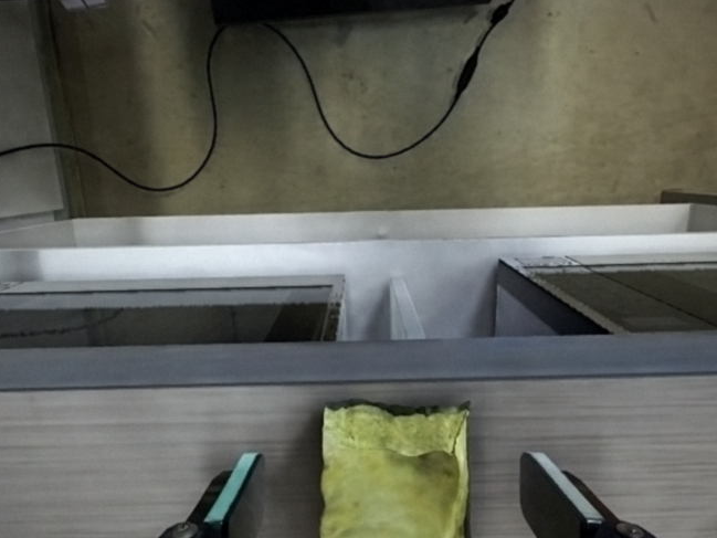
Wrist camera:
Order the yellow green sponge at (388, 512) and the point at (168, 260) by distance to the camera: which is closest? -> the yellow green sponge at (388, 512)
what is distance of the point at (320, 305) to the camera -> 44 centimeters
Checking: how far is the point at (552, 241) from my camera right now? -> 56 centimeters
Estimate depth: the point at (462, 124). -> 100 centimeters
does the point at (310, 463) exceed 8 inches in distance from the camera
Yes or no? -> no
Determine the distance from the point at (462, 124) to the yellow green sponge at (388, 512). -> 99 centimeters
